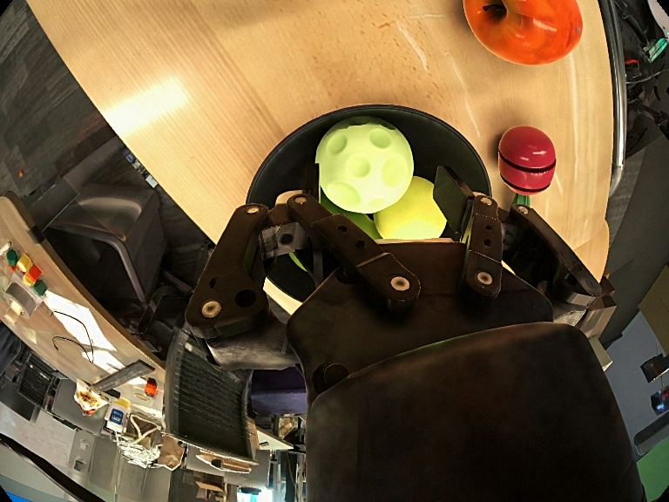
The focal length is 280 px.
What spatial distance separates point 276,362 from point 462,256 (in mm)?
68

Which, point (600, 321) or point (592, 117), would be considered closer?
point (592, 117)

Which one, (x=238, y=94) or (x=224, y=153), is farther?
(x=224, y=153)

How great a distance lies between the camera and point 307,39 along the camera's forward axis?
0.500 ft

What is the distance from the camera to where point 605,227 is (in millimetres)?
411

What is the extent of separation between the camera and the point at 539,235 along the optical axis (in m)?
0.095

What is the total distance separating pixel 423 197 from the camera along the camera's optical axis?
0.186 m

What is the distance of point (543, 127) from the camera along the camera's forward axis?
0.191 m

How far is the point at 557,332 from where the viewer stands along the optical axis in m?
0.035

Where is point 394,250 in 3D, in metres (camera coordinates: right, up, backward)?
(0.019, 0.000, -0.090)

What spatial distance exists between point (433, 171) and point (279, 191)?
0.123 meters

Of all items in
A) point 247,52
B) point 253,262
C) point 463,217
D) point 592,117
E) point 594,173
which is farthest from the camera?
point 594,173

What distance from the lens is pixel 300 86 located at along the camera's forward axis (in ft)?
0.574

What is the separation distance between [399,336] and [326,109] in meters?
0.175

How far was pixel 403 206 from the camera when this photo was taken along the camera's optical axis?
18.8 cm

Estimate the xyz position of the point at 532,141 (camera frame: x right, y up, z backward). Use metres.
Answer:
(0.148, 0.082, -0.163)
